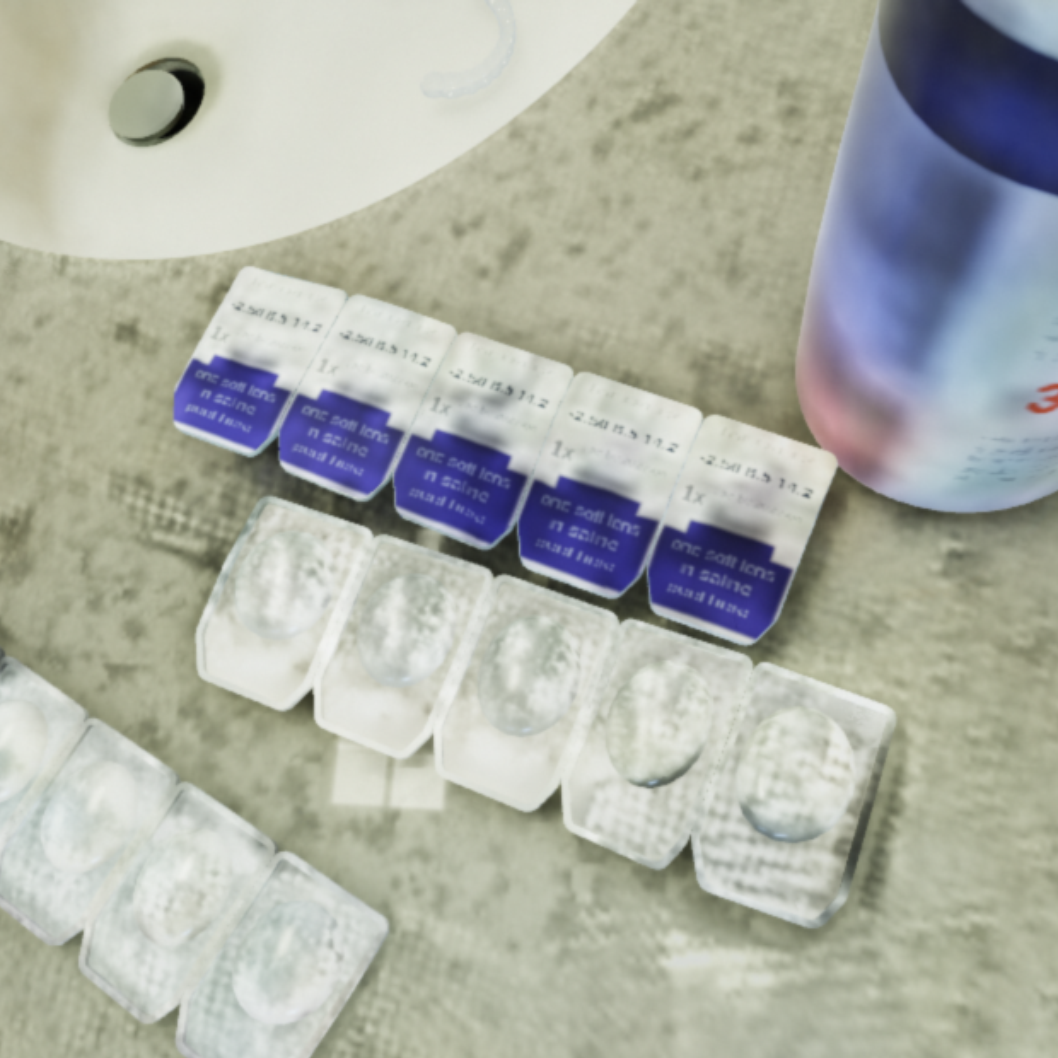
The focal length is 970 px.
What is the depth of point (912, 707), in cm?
19.6
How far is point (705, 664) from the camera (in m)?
0.21
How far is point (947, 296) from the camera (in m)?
0.14
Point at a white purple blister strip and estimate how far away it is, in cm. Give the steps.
Pixel: (446, 447)
Opposite edges: (198, 343), (802, 554)
Span in pixels = sqrt((802 - 198)**2 + (554 - 343)**2) = 640 px
Physical span ~ 14.5 cm
Distance from the camera = focal length * physical span / span in pixels = 970 * 14.5 / 640 = 22.0 cm
